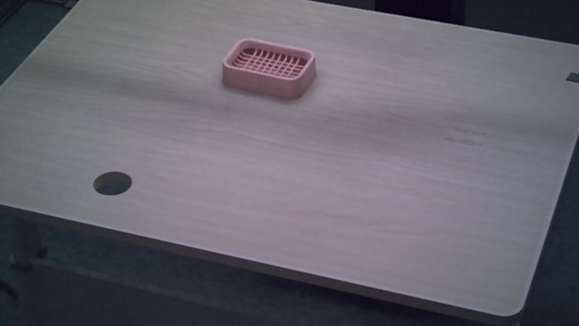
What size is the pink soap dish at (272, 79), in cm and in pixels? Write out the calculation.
Actual span ≈ 13.2 cm
Edge pixels: (223, 59), (314, 78)
Apparent span = √((314 − 223)² + (78 − 59)²) = 93 px
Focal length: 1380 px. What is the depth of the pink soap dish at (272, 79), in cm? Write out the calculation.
Depth = focal length × actual span ÷ apparent span = 1380 × 13.2 ÷ 93 = 195.9 cm
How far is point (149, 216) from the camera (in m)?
1.724
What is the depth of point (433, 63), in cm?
199.2
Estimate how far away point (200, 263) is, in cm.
259.0
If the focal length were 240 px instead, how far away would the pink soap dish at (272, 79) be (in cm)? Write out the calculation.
Depth = focal length × actual span ÷ apparent span = 240 × 13.2 ÷ 93 = 34.1 cm
